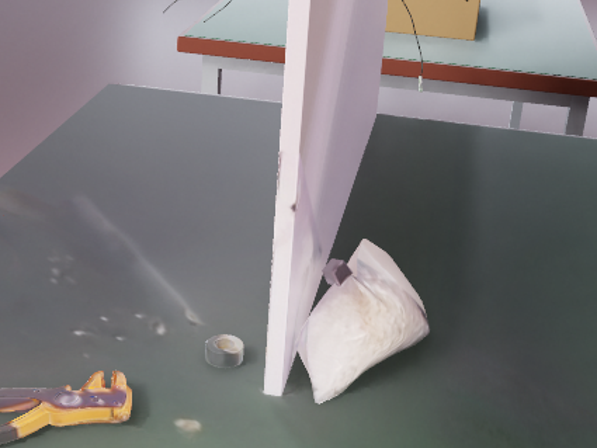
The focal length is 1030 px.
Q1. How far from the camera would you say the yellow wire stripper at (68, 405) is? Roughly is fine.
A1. The yellow wire stripper at (68, 405) sits about 100 centimeters away.

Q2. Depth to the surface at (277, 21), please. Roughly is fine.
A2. That's 261 centimeters.

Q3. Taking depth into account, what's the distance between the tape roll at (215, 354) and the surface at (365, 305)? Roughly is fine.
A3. ~17 centimeters

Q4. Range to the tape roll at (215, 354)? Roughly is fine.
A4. It's about 111 centimeters away.

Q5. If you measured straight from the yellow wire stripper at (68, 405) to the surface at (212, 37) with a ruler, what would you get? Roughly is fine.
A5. ~155 centimeters

